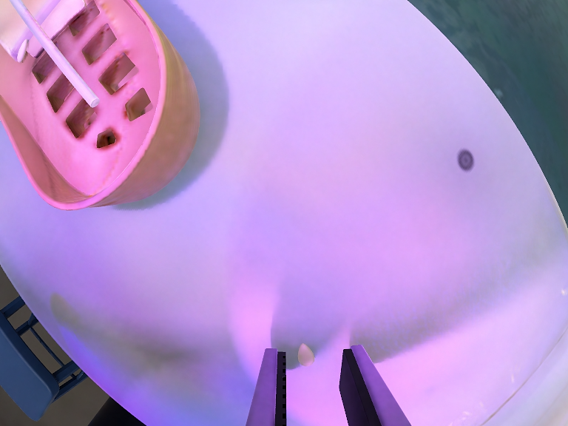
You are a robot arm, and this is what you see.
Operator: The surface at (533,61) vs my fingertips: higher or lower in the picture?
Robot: Higher
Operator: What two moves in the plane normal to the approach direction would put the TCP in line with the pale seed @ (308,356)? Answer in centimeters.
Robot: left: 0.1 and up: 0.2
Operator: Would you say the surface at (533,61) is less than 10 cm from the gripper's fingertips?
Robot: Nope
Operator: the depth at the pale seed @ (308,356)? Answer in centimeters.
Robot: 10.3
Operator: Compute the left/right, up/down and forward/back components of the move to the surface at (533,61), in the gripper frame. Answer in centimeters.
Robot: right: 18.6, up: 17.4 and forward: 6.4
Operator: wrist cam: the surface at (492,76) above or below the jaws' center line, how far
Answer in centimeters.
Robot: up: 14.8
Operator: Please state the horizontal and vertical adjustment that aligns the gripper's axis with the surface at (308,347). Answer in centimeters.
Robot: left: 0.2 and up: 0.5
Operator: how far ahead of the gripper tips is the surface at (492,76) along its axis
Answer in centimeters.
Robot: 6.3
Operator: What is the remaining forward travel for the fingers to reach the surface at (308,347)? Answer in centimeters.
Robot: 1.1
